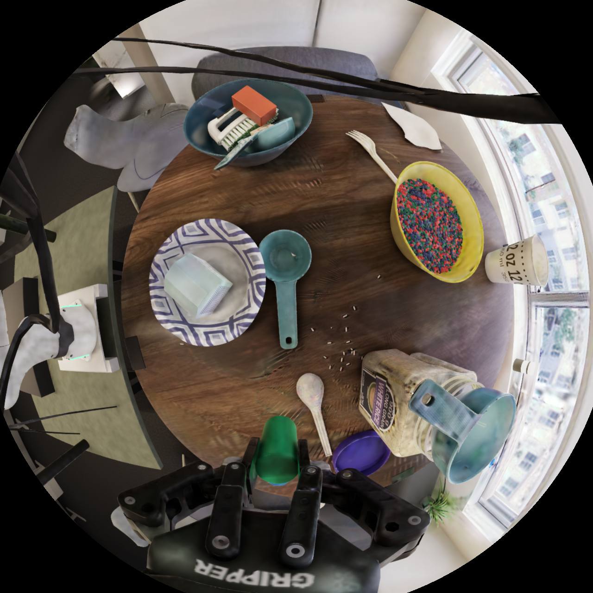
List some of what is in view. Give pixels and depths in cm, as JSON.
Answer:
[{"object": "yellow bowl", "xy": [469, 244], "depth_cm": 26.0}, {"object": "teal container", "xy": [462, 429], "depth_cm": 10.0}, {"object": "green cylinder", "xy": [274, 442], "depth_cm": 12.4}, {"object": "light spoon", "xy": [310, 390], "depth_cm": 26.8}, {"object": "teal scoop", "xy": [280, 260], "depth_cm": 27.4}, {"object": "teal measuring cup", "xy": [254, 141], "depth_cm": 21.8}]

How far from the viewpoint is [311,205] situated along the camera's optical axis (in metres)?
0.282

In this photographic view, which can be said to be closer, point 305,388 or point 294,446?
point 294,446

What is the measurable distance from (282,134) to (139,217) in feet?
0.791

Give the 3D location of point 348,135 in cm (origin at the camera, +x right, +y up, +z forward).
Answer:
(8.7, 27.0, 29.0)

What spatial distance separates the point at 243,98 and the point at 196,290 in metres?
0.261

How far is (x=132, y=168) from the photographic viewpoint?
32.89 inches

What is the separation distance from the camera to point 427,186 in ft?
0.857

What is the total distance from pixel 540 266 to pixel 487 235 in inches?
5.31

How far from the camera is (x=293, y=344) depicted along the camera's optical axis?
27.1cm

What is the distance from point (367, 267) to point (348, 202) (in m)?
0.097

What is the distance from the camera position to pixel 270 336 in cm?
27.6

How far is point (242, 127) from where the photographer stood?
0.789ft

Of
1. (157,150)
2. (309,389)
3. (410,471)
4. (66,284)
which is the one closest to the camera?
(309,389)

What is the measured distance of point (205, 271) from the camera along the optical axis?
8.26 inches

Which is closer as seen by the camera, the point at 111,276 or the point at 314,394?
the point at 314,394

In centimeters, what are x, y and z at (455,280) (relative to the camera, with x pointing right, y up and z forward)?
(20.9, 2.0, 23.3)

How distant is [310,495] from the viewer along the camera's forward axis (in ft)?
0.219
